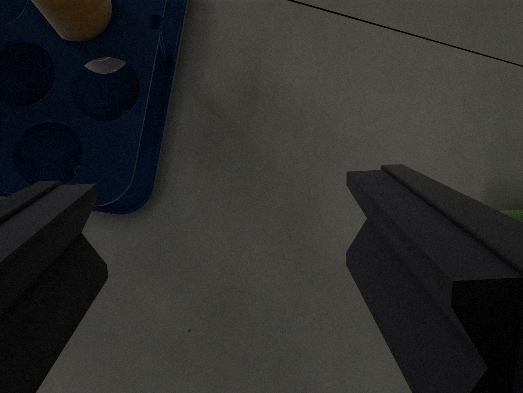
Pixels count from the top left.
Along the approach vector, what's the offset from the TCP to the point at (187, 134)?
Close to 0.152 meters.
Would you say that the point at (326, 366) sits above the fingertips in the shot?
No.
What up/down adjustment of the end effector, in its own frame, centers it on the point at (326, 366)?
The gripper's vertical error to the point at (326, 366), expressed in its own frame, is 0.112 meters down.
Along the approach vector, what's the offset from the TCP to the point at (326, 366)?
Close to 0.113 meters.
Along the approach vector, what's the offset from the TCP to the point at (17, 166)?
Close to 0.142 meters.
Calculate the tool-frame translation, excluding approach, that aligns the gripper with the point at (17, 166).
The gripper should go 0.107 meters to the left and 0.015 meters down.
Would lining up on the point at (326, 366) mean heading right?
Yes
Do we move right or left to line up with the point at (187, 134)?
left
